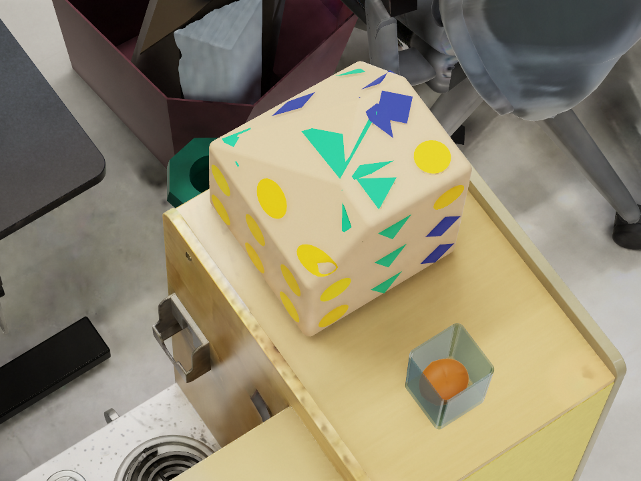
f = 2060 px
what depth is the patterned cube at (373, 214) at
1.83 m

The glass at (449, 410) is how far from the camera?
1.90 m

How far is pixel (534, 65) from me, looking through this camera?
2.65 m

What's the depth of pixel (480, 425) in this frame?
1.94 m

